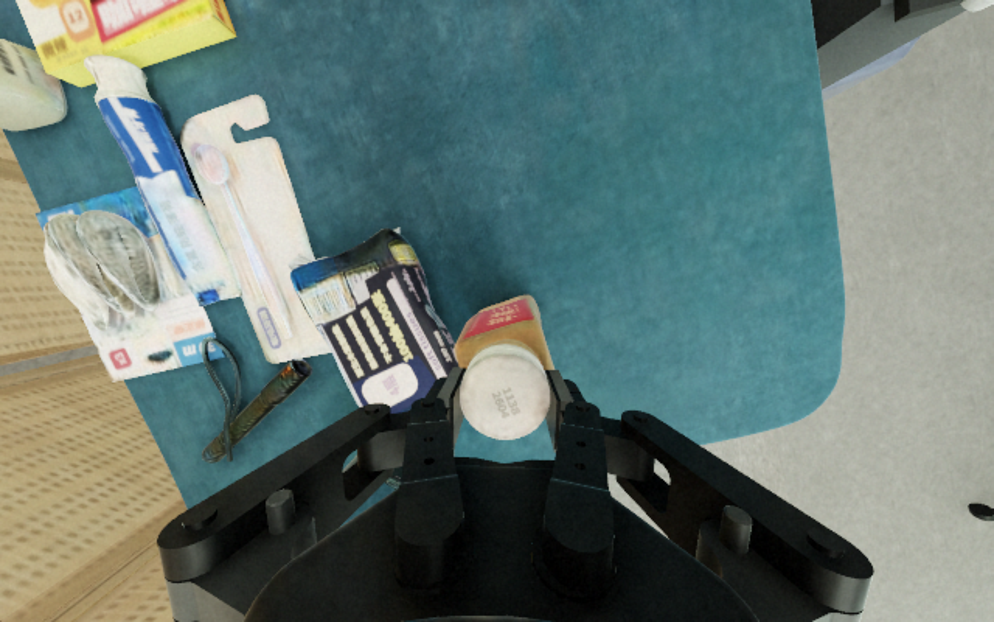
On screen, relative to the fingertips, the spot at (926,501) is lower.
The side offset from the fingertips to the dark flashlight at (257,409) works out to 23.8 centimeters to the left.
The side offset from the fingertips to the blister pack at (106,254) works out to 33.8 centimeters to the left.
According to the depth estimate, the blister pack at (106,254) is 25.5 centimeters from the camera.
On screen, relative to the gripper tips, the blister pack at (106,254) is higher.
